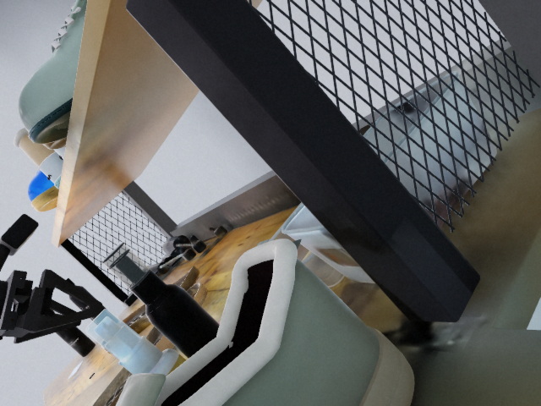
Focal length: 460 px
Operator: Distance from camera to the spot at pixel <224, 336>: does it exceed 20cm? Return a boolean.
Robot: true
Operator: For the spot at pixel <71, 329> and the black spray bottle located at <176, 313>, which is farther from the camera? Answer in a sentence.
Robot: The spot at pixel <71, 329> is farther.
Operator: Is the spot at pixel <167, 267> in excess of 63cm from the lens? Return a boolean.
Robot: true
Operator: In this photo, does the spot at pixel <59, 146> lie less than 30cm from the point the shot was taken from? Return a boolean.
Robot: false
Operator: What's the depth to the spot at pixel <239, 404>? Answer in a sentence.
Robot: I'd say 19.6cm.
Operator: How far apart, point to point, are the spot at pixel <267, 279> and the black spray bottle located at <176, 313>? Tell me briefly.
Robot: Roughly 12.8cm in a straight line.
